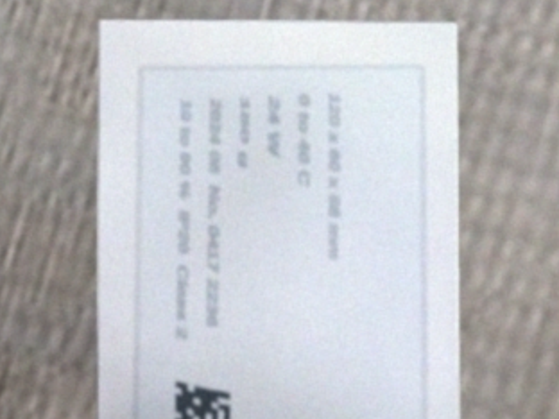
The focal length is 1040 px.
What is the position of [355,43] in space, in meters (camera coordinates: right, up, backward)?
(0.013, 0.028, -0.179)

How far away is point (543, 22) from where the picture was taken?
1.145 feet

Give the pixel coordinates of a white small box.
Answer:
(233, 316)

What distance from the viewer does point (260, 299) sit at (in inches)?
6.90

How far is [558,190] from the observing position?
1.130 feet

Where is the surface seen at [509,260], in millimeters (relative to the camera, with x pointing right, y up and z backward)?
(76, -17, -343)

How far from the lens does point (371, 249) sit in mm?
175

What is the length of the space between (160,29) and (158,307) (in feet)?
0.156

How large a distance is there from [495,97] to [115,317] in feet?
0.677

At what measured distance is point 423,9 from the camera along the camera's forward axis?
35.1 cm

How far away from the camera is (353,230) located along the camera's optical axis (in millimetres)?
176

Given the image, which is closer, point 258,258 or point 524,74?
point 258,258

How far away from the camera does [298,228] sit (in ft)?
0.578

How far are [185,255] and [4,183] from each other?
192 millimetres

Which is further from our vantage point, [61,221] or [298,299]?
[61,221]

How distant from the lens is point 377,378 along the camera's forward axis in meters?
0.173

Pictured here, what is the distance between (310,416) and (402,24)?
0.068 m

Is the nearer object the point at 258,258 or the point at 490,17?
the point at 258,258
